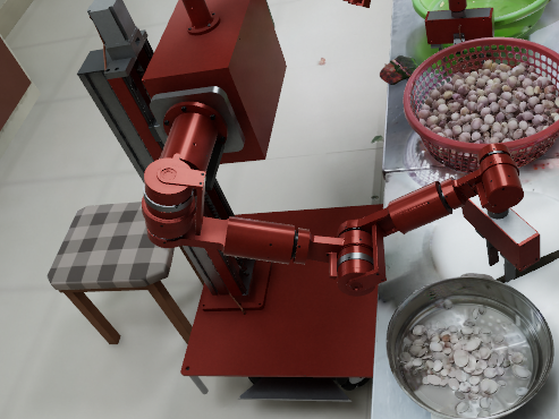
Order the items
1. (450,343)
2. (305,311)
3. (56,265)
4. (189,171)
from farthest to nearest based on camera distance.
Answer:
(56,265)
(305,311)
(450,343)
(189,171)

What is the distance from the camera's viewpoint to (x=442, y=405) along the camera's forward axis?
3.761 ft

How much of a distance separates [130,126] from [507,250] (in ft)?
2.665

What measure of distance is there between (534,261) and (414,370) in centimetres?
29.4

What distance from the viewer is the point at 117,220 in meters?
2.015

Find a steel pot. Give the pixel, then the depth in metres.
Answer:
(501, 319), 1.223 metres

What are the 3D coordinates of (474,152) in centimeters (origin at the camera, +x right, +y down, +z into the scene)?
(41.2, -12.1, 136.4)

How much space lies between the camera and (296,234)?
1.089m

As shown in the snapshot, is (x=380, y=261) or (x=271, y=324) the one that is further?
(x=271, y=324)

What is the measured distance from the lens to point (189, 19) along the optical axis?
1.253 metres

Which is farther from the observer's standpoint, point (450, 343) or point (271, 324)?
point (271, 324)

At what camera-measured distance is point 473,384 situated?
115.0cm

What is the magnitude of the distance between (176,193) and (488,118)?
2.708ft

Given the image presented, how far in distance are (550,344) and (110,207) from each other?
141.5 centimetres

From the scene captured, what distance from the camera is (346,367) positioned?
5.353 ft

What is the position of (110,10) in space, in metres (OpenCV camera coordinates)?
(-0.318, -0.374, 1.204)

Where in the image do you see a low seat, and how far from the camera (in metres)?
(100, 242), 1.968 metres

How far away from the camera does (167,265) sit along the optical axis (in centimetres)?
185.9

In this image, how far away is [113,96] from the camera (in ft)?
4.413

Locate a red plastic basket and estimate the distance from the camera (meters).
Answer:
(432,138), 1.412 meters
